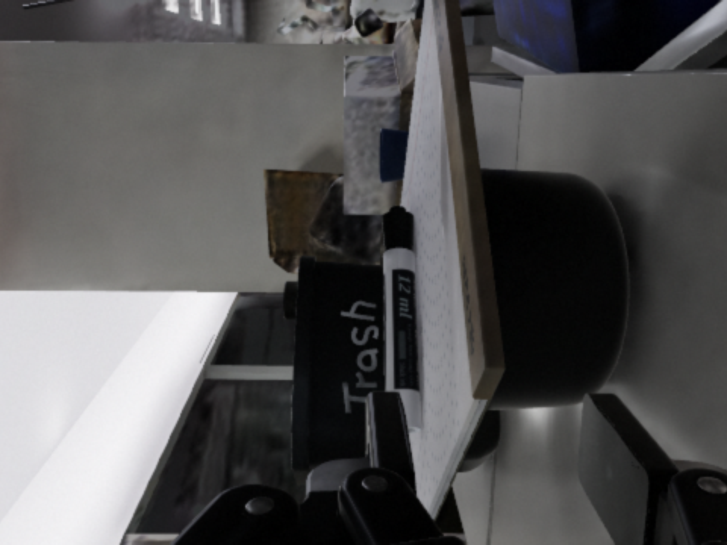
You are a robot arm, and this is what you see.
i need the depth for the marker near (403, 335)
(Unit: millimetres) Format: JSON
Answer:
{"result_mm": 362}
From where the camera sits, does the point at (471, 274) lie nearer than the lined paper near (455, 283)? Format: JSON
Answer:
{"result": true}
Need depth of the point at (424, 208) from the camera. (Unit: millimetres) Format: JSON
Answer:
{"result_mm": 344}
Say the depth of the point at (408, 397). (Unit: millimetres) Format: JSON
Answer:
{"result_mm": 349}
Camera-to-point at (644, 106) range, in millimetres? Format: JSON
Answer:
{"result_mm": 322}
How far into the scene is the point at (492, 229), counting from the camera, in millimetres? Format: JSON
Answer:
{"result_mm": 322}
